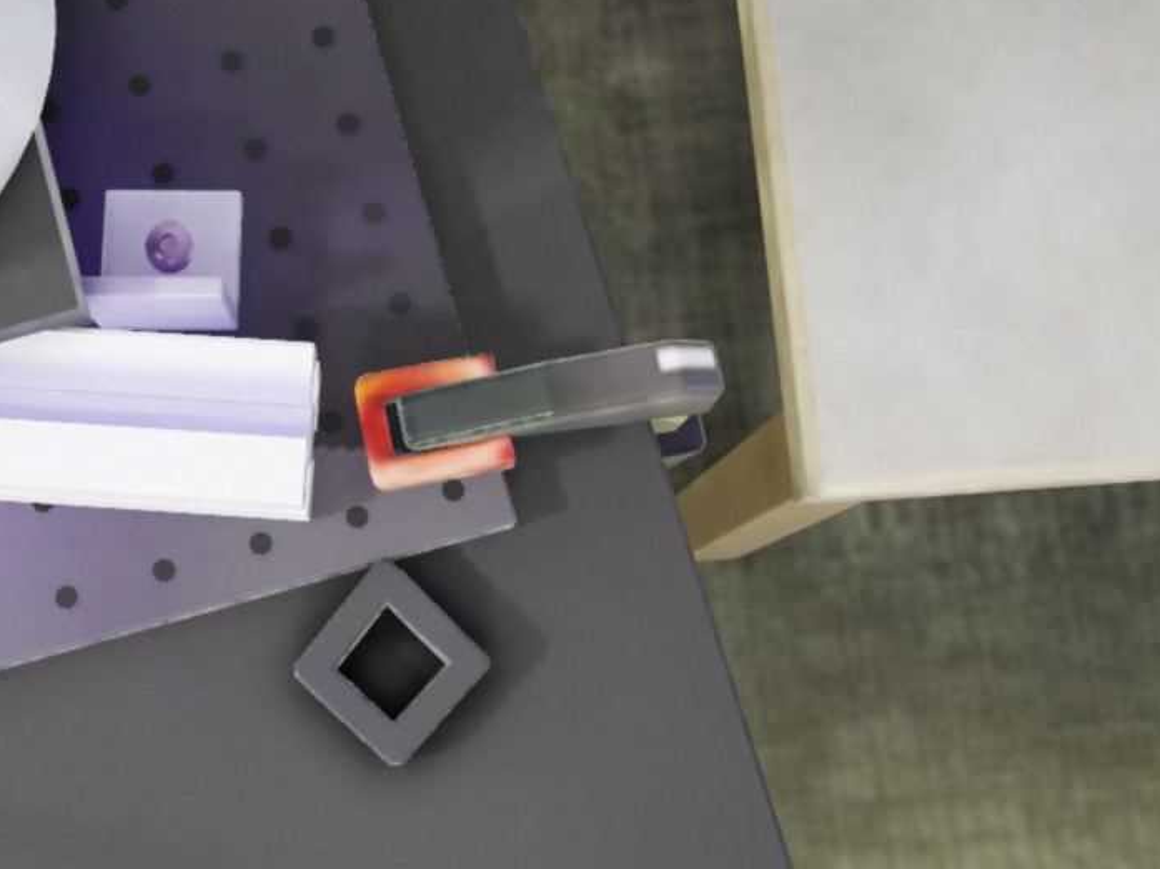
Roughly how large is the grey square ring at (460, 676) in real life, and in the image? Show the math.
Physical span ≈ 3.6 cm
Opposite edges: (336, 613), (446, 714)
Apparent span = √((446 − 336)² + (714 − 613)²) = 149 px
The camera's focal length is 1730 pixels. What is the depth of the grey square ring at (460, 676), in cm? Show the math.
Distance from the camera = focal length × physical span / apparent span = 1730 × 3.6 / 149 = 41.8 cm
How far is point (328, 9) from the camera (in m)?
0.46
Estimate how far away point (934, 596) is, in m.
1.18
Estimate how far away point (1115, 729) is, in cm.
115.6
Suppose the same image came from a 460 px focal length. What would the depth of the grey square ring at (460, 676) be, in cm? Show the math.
Distance from the camera = focal length × physical span / apparent span = 460 × 3.6 / 149 = 11.1 cm
